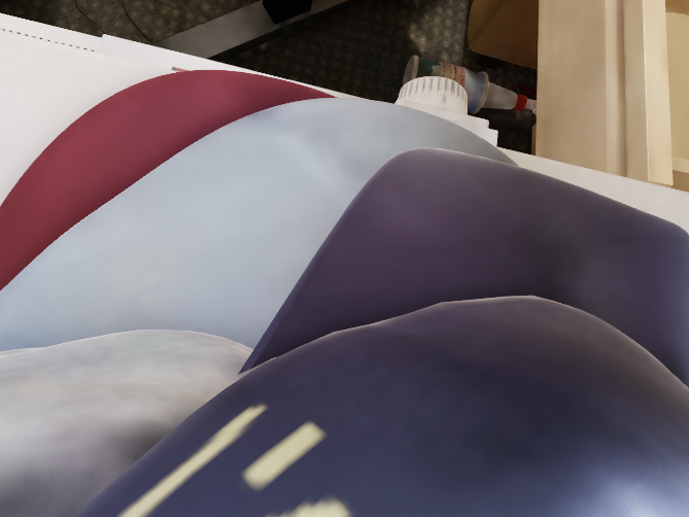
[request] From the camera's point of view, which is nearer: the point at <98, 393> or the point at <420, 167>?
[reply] The point at <98, 393>
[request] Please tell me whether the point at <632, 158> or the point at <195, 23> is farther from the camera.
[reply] The point at <195, 23>
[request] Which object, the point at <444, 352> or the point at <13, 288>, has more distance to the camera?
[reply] The point at <13, 288>
